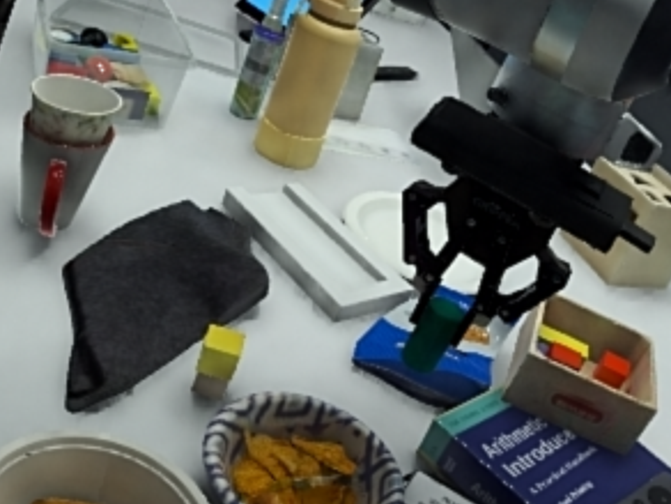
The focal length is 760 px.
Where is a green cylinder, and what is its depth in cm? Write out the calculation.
Position in the image: (417, 355)
Endpoints: (414, 370), (449, 299)
Apparent size = √((449 - 414)² + (370 - 299)²) = 79 px
Actual size ≈ 6.2 cm
Depth = focal length · actual size / apparent size = 760 · 6.2 / 79 = 59.6 cm
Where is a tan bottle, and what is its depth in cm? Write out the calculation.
Position in the image: (309, 120)
Endpoints: (279, 165), (332, 18)
Apparent size = √((332 - 279)² + (165 - 18)²) = 156 px
Actual size ≈ 21.1 cm
Depth = focal length · actual size / apparent size = 760 · 21.1 / 156 = 102.8 cm
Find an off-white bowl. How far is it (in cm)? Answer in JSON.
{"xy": [116, 461], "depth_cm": 44.2}
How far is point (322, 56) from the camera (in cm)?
95.0
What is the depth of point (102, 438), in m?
0.440
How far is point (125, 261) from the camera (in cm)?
67.7
